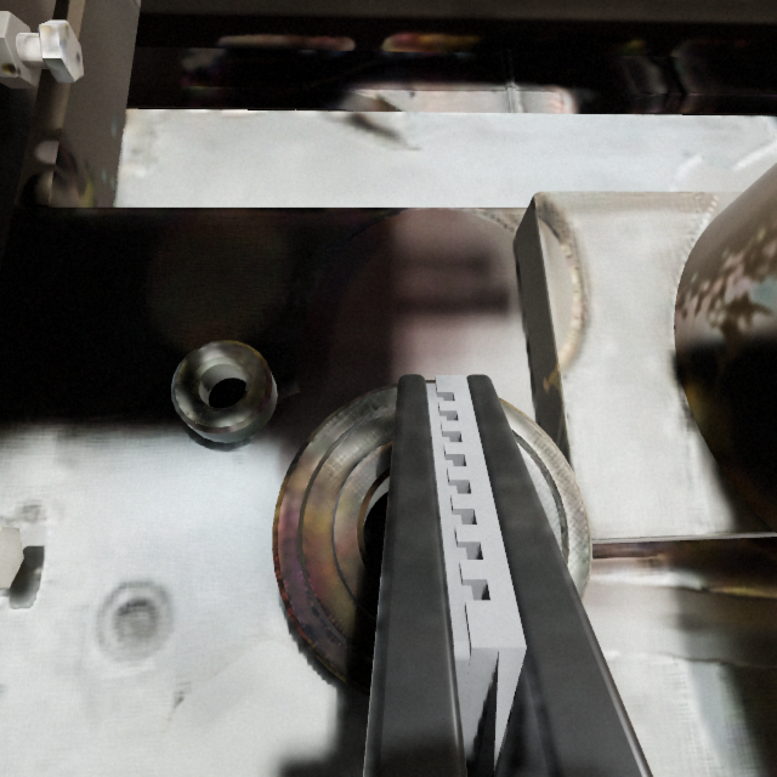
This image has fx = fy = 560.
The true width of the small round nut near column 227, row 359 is 1.9cm.
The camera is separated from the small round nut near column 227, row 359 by 10.7cm.
